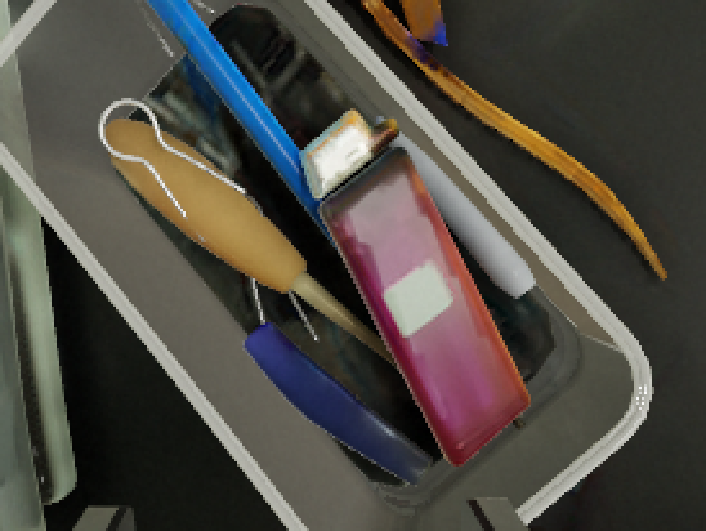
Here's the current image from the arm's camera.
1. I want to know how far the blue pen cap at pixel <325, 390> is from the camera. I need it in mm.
227 millimeters
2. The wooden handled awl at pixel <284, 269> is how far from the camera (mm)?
229 millimeters
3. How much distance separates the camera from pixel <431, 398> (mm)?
212 millimeters
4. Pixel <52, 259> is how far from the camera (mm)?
269 millimeters
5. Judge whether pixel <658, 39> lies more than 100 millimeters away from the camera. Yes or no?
Yes
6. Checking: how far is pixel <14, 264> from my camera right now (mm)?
250 millimeters
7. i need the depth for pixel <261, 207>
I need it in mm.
240 millimeters
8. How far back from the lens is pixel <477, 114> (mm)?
244 millimeters
